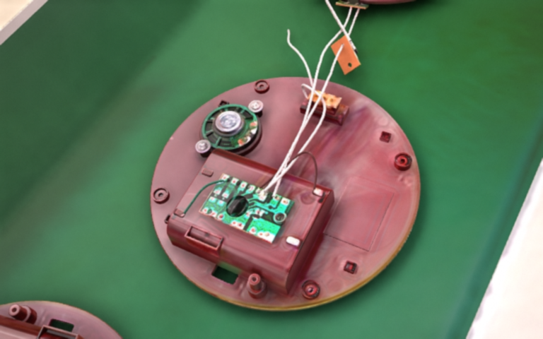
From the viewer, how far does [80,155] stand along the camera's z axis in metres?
0.292

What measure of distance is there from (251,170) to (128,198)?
0.223ft

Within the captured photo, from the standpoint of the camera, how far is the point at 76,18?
0.351 meters

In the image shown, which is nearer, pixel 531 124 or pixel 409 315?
pixel 409 315

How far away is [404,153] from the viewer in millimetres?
259

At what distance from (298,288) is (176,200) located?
0.237 feet

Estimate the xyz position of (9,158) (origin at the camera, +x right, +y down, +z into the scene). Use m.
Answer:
(-0.138, -0.006, 0.296)

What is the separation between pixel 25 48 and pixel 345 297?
24.4cm

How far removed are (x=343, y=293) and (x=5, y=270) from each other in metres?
0.156

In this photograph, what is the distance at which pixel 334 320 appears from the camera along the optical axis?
0.758ft

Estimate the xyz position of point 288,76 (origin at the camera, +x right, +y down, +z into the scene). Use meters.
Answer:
(0.009, -0.051, 0.305)

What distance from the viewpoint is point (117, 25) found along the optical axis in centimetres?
34.3

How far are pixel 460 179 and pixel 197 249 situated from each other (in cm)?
12.4

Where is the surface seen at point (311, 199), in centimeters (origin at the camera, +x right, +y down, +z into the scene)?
(1.7, 1.3, 23.7)

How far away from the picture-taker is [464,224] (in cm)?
24.8

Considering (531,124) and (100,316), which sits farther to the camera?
(531,124)

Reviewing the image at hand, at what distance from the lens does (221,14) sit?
33.8cm

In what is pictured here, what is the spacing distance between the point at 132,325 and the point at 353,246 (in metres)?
0.100

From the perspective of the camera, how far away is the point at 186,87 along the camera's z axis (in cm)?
31.0

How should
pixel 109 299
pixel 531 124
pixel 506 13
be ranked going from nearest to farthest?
pixel 109 299
pixel 531 124
pixel 506 13

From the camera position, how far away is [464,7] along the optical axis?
1.046ft

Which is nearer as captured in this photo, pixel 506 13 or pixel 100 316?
pixel 100 316

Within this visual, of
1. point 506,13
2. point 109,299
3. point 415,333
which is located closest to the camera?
point 415,333
